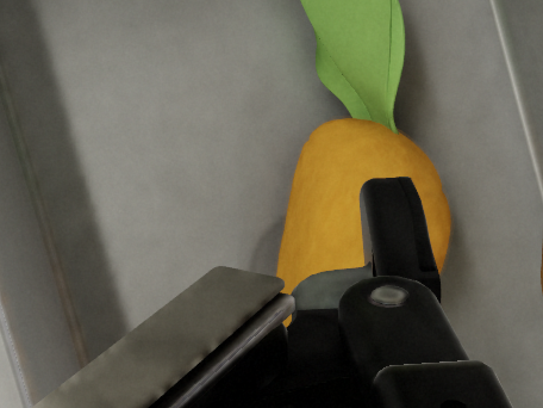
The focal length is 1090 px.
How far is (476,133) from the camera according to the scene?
314 millimetres

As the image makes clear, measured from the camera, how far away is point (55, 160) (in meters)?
0.297

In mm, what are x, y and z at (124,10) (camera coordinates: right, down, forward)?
(-40, -53, 301)

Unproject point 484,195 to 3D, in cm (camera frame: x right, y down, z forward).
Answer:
(6.1, -0.3, 31.4)

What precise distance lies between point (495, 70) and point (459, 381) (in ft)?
0.734

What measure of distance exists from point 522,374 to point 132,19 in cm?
14.9

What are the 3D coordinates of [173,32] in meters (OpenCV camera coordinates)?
(-0.027, -0.047, 0.302)

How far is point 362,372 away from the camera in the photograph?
11.5 cm

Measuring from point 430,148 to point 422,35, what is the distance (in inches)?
1.26

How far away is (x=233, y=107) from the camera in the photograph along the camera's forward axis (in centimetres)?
30.4

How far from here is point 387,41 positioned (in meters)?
0.268

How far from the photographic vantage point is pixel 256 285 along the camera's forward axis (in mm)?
124

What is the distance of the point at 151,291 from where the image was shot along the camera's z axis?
30.0 centimetres

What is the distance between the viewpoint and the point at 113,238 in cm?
29.9

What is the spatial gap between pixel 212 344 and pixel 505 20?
8.82 inches

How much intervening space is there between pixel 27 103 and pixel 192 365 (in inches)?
7.89

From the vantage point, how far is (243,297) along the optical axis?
0.398 feet
